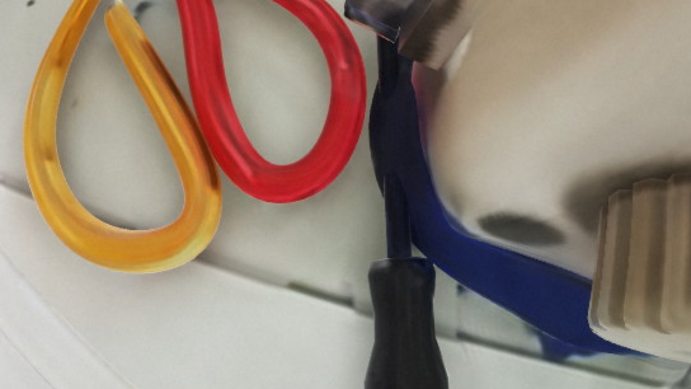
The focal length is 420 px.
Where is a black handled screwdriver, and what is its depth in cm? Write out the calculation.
Pixel: (400, 345)
Endpoints: (368, 364), (444, 364)
Span in the image = 444 - 368 = 76 px
Actual span ≈ 1.9 cm
Distance from the camera = focal length * actual span / span in the image = 420 * 1.9 / 76 = 10.5 cm
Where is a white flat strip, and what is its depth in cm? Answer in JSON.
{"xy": [10, 290], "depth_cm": 8.0}
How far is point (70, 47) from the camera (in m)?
0.084
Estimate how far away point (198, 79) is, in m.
0.094
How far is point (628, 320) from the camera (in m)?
0.045
